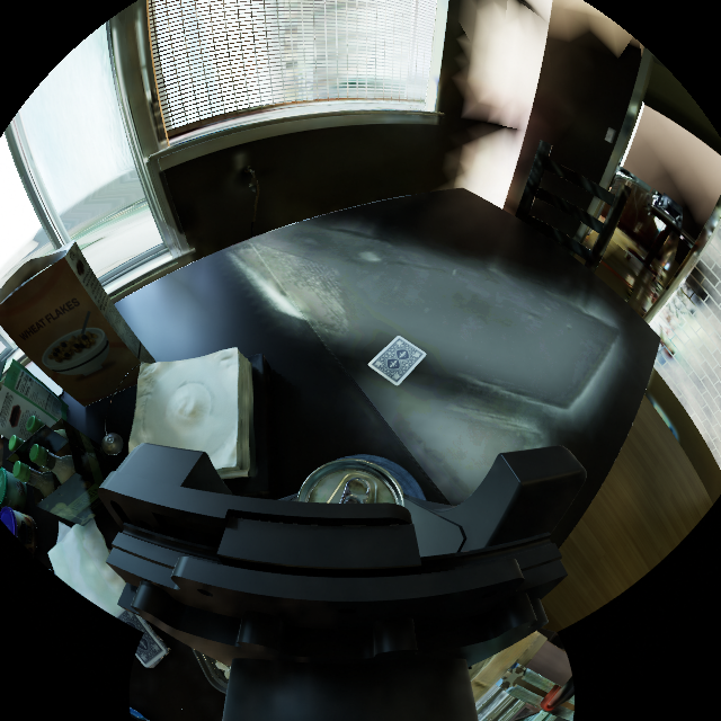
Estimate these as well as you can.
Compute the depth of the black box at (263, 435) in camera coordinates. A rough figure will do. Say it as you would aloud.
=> thirty-seven centimetres
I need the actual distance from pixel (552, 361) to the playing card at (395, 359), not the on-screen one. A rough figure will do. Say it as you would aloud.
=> thirty-three centimetres
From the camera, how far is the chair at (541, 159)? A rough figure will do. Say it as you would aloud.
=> seventy-eight centimetres
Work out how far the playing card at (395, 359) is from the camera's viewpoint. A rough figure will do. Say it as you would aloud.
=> forty-nine centimetres
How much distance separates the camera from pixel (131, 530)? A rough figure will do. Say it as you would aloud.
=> four centimetres
